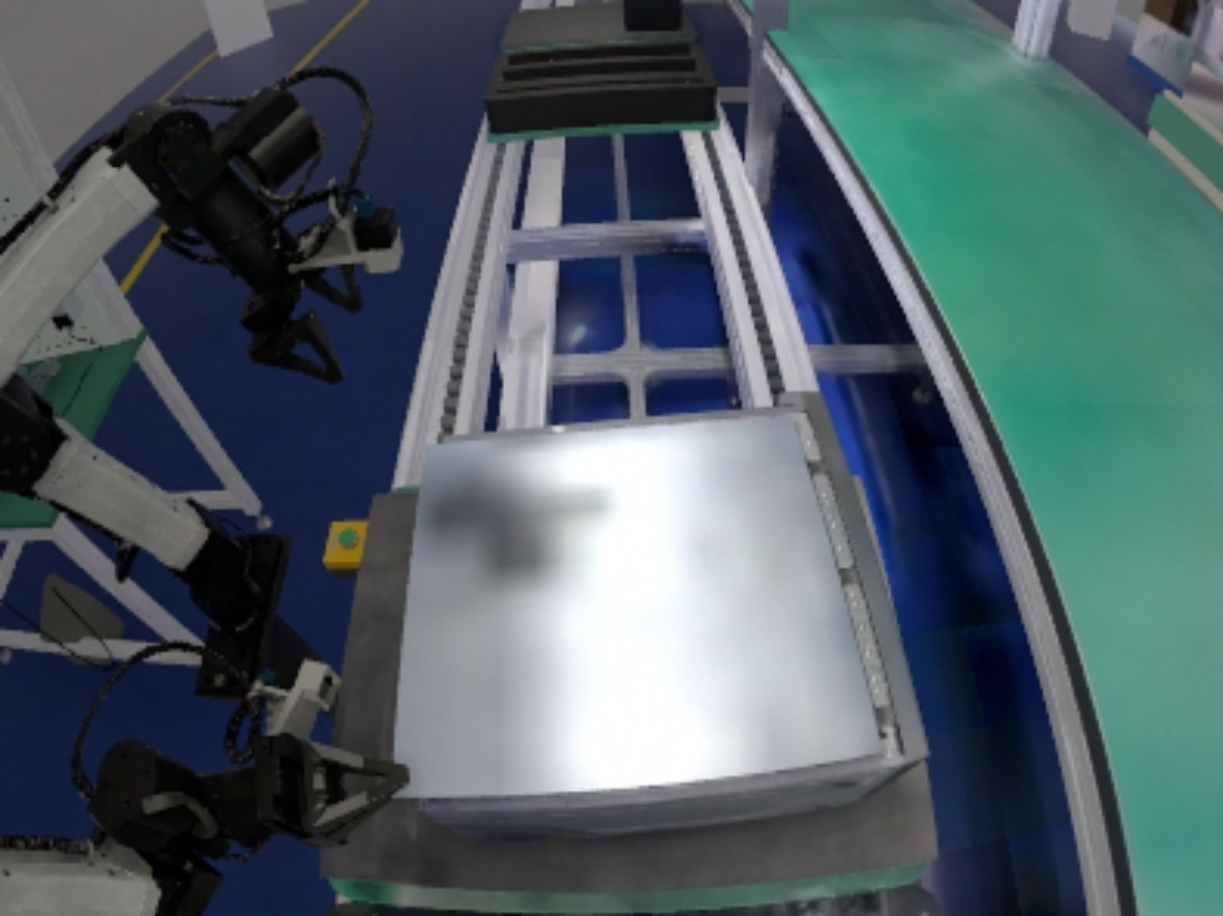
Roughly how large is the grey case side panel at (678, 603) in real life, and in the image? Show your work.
Physical span ~ 35.4 cm
Edges: (403, 625), (843, 591)
Span in pixels = sqrt((843 - 403)**2 + (625 - 591)**2) = 441 px
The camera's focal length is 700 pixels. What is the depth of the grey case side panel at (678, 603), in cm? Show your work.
Depth = focal length * physical span / span in pixels = 700 * 35.4 / 441 = 56.2 cm
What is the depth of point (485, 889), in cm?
56.4
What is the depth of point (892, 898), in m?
0.53
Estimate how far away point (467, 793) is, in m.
0.45
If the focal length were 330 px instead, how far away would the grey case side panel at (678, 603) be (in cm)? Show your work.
Depth = focal length * physical span / span in pixels = 330 * 35.4 / 441 = 26.5 cm
